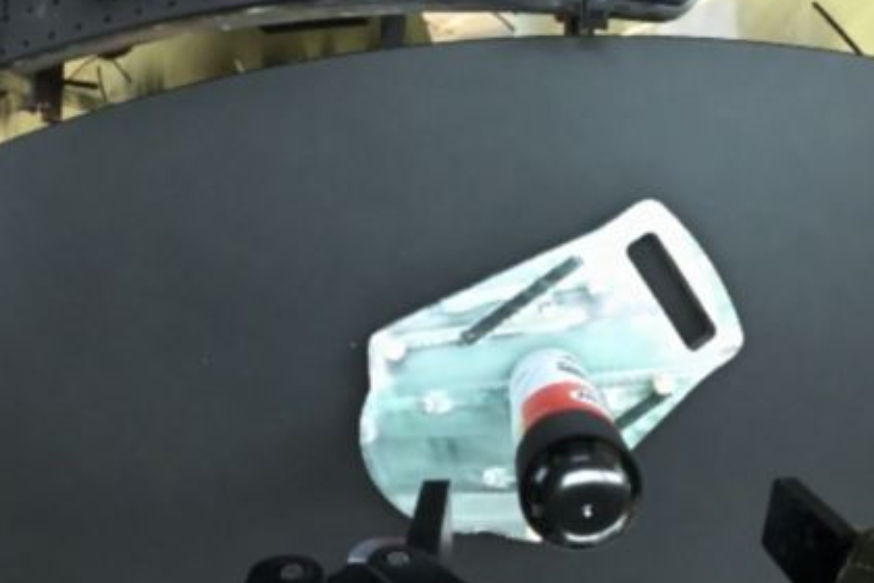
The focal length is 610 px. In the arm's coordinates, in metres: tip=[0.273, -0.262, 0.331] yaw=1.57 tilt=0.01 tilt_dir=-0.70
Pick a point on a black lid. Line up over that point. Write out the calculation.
Black lid: pixel (587, 463)
Spot straight below the gripper: (543, 334)
Gap right in the picture ≈ 0.004 m
Gap up in the picture ≈ -0.016 m
Picture right, in the arm's axes = (cos(yaw), sin(yaw)) = (cos(1.57), sin(1.57)) = (0.001, 1.000)
Picture up, in the arm's axes = (-sin(yaw), cos(yaw)) = (-1.000, 0.001)
Move = gap right × picture right + gap up × picture up = 0.004 × (0.001, 1.000) + (-0.016) × (-1.000, 0.001) = (0.016, 0.004) m
Target = tip + move = (0.273, -0.262) + (0.016, 0.004) = (0.289, -0.258) m
Length of the move = √(0.016² + 0.004²) = 0.016 m
Lined up before the move (within 0.02 m)? 0.016 < 0.02, so yes
